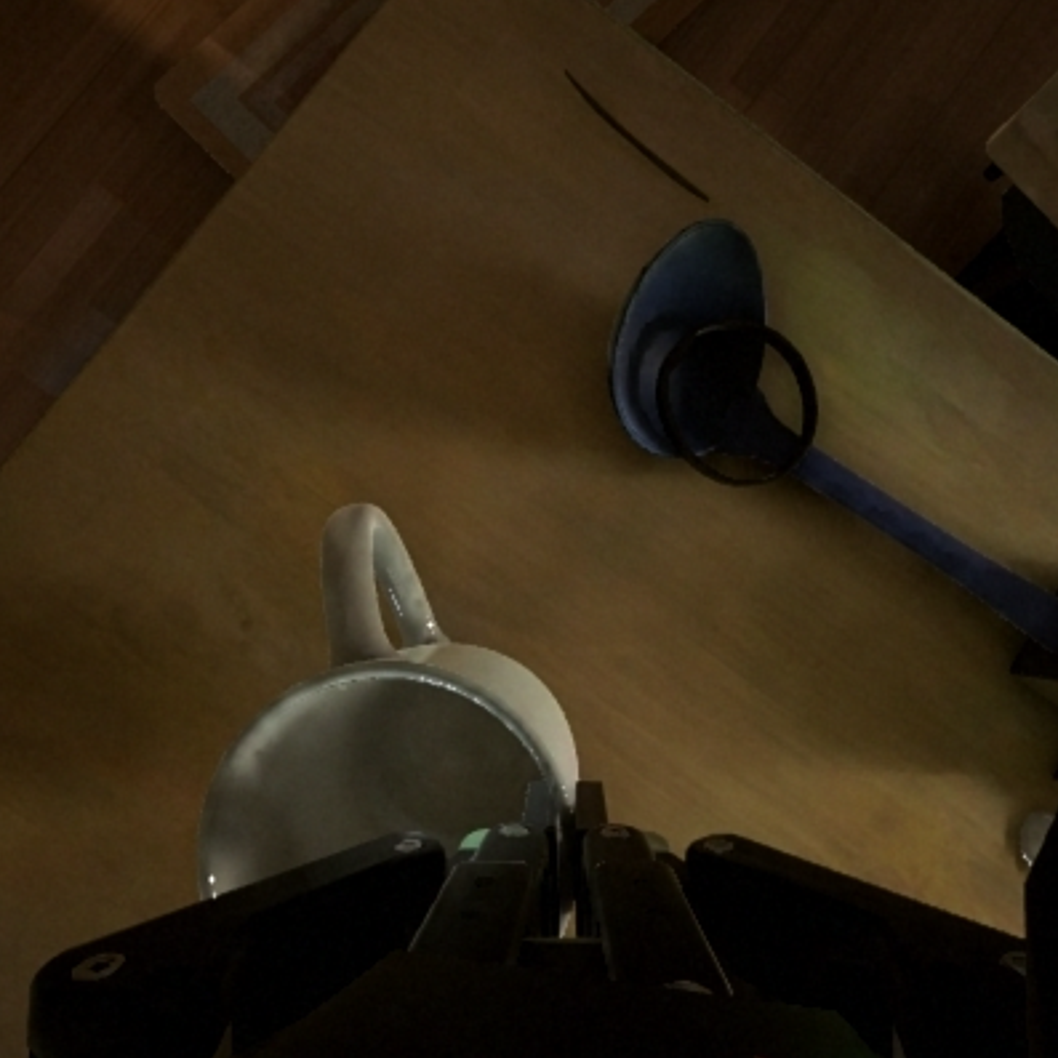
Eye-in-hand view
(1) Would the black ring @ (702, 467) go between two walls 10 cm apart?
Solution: Yes
